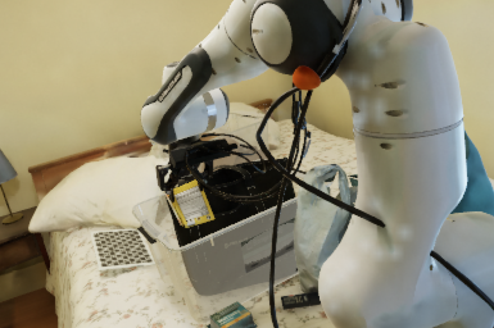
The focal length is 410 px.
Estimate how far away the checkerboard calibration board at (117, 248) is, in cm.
151.6
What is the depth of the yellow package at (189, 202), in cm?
103.0
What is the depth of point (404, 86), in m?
0.40
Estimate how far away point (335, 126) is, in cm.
269.5
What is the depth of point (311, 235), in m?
1.10
